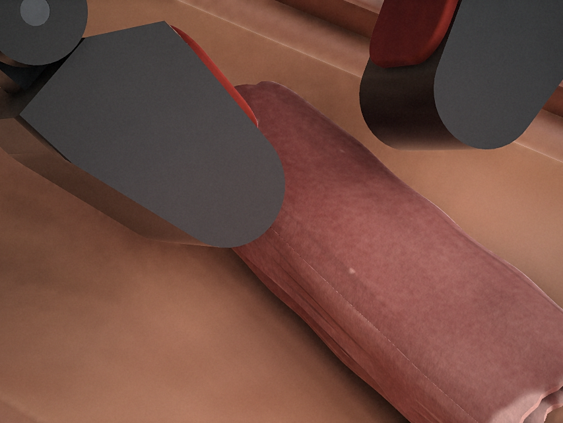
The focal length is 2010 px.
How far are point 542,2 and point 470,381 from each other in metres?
0.090

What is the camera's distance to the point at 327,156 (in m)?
0.453

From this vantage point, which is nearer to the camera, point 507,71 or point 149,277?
point 507,71

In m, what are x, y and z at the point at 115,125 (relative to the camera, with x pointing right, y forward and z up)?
(-0.033, 0.397, 0.017)

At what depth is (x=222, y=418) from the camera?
16.53 inches

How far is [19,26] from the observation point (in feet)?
1.270

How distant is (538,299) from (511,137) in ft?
0.132

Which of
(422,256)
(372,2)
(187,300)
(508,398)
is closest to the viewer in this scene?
(508,398)

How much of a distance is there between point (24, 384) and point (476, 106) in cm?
11.3

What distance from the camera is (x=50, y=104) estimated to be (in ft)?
1.284

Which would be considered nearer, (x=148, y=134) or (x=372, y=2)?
(x=148, y=134)

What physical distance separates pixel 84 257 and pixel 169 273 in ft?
0.069

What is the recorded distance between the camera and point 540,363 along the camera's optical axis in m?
0.393

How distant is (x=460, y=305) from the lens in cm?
40.8

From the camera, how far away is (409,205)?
1.431 ft

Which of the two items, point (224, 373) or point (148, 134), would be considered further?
point (224, 373)

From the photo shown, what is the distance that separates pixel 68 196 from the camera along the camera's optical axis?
19.14 inches

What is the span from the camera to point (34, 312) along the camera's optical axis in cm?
45.1

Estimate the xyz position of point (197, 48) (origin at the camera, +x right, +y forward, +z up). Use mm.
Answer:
(-17, 405, 33)

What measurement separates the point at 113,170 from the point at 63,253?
0.248ft

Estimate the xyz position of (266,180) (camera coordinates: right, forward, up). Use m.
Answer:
(-0.003, 0.409, 0.006)

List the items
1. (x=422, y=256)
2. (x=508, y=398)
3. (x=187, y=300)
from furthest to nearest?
1. (x=187, y=300)
2. (x=422, y=256)
3. (x=508, y=398)

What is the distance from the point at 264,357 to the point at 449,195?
72mm
